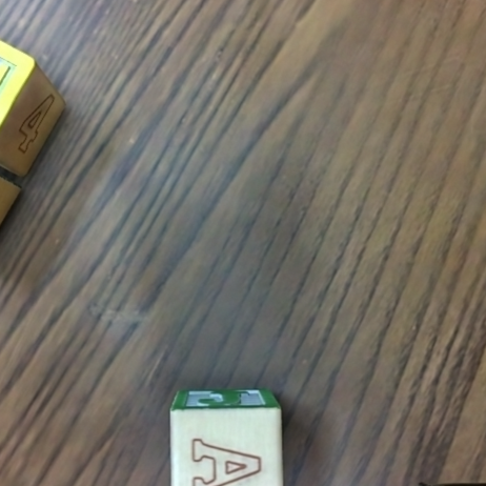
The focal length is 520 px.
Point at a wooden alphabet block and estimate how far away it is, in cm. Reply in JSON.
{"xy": [227, 429], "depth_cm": 13.5}
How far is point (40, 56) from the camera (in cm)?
17.2
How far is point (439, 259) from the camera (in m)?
0.168
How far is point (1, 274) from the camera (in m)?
0.167
